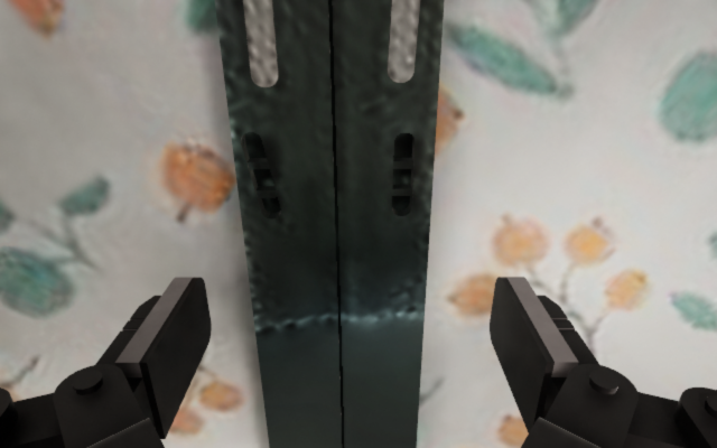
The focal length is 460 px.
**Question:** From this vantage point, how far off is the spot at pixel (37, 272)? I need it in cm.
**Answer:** I'd say 17.3cm.

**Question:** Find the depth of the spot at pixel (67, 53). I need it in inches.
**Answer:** The depth is 5.6in.

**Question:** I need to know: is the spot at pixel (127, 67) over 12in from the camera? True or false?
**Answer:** False

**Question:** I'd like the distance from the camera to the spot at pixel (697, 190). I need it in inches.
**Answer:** It's roughly 6.6in from the lens.

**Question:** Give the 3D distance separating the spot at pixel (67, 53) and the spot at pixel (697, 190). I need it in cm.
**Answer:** roughly 21.8cm

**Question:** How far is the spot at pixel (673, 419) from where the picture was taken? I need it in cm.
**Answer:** 8.7cm from the camera.

